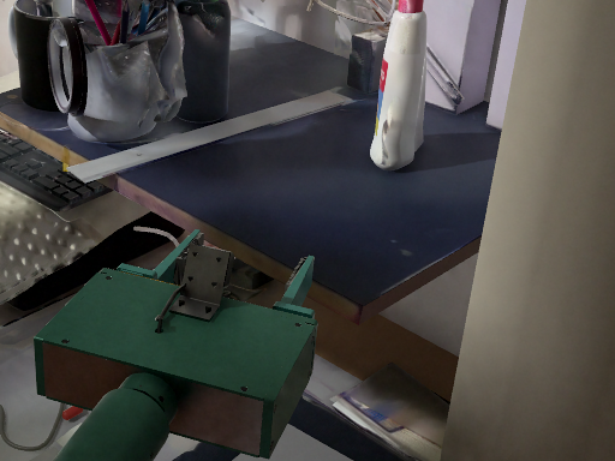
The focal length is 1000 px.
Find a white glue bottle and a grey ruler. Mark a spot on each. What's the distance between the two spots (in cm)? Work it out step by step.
White glue bottle: pixel (406, 137), depth ≈ 97.0 cm
Grey ruler: pixel (208, 136), depth ≈ 101.4 cm
Gap in the image plane ≈ 19.7 cm
Depth gap = 101.4 - 97.0 = 4.4 cm
Distance = sqrt(gap in the image plane^2 + depth gap^2) = sqrt(19.7^2 + 4.4^2) = 20.2 cm
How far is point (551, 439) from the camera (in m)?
0.473
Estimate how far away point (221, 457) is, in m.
1.106
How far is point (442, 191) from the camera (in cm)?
95.5
